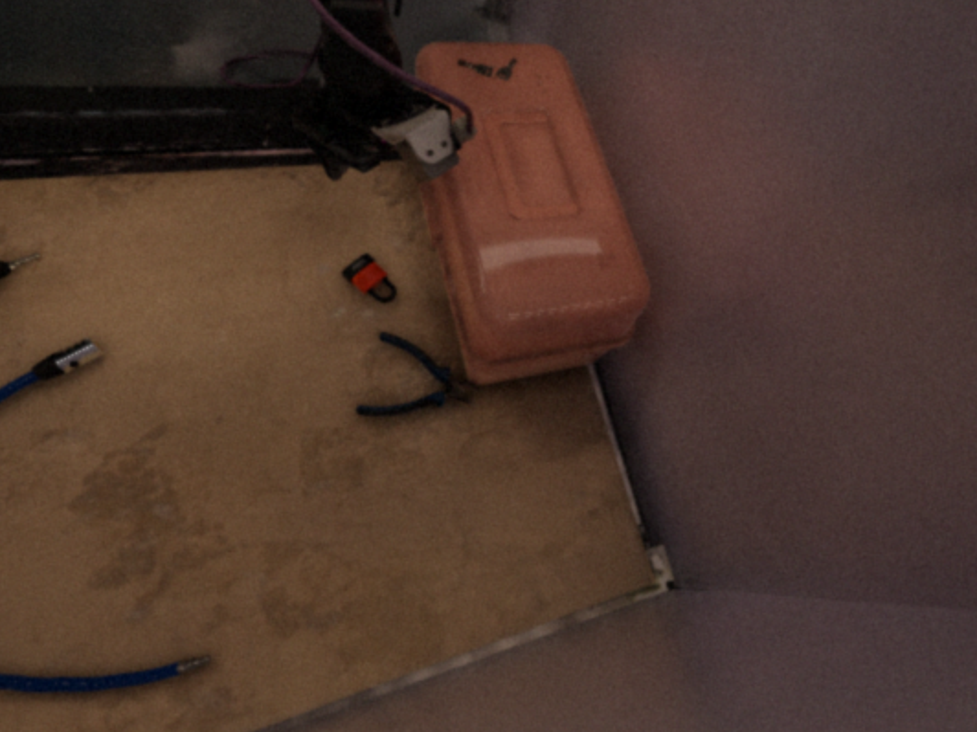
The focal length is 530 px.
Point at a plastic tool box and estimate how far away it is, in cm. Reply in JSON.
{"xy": [507, 233], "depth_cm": 58.5}
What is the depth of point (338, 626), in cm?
58.6
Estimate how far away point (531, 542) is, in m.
0.67
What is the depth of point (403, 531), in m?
0.64
